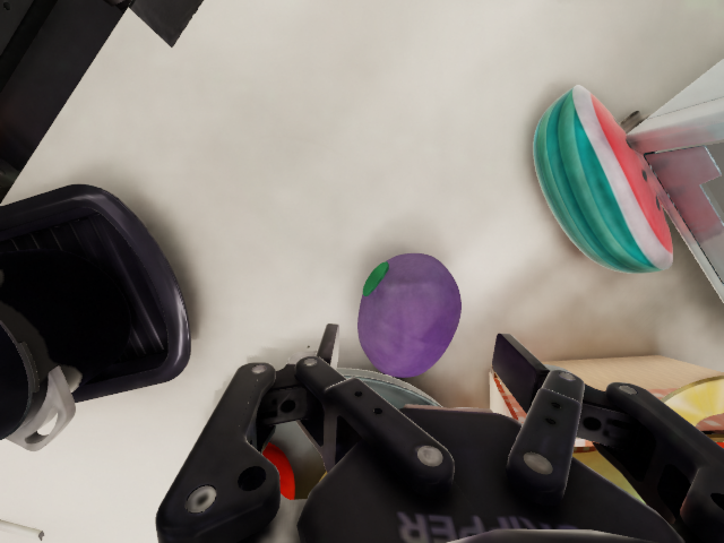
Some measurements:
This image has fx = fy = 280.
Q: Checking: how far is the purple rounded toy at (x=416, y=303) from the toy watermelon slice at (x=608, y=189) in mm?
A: Approximately 124 mm.
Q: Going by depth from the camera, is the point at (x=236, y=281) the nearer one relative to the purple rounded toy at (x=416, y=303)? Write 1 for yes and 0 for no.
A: 0
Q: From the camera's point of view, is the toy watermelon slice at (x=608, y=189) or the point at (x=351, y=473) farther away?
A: I think the toy watermelon slice at (x=608, y=189).
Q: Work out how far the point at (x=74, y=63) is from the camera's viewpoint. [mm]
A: About 236 mm from the camera.
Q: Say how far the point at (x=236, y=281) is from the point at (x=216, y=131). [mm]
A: Approximately 112 mm.
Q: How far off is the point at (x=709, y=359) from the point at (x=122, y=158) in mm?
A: They're about 492 mm apart.
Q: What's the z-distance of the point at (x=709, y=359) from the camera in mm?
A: Estimated at 236 mm.
